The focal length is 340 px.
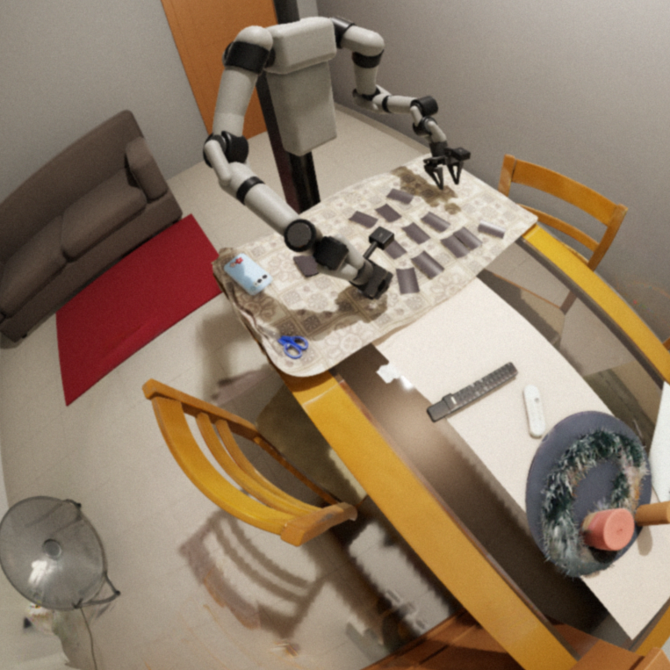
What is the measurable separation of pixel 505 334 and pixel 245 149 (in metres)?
0.72

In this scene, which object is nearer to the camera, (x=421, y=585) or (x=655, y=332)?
(x=421, y=585)

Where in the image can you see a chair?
[511,167]

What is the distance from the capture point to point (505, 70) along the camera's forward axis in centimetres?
128.2

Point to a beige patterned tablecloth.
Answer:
[324, 319]

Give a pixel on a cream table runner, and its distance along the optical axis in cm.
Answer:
(416, 351), 73.0 cm

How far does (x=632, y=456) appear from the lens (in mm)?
478

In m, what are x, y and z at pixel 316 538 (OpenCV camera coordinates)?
(-0.074, 0.816, 1.175)

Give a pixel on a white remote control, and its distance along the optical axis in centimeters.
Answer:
(529, 399), 62.6 centimeters

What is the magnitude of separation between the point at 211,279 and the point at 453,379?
5.291 ft

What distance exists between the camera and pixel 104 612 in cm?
98.3

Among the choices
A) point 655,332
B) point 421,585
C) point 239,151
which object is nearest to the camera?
point 239,151

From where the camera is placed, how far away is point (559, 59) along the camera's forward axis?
97.0 centimetres

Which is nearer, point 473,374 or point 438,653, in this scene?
point 473,374

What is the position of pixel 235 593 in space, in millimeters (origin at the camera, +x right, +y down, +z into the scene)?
(-414, 1077, 1070)

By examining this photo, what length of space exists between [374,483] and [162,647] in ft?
4.83

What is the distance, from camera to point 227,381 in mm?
1564

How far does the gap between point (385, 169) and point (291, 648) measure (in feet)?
9.51

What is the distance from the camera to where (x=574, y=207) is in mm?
1472

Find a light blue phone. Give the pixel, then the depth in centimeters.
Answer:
(248, 274), 85.4 centimeters

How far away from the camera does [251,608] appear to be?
1.03 metres

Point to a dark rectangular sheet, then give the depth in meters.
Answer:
[407,282], 0.819 meters

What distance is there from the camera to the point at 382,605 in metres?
1.01
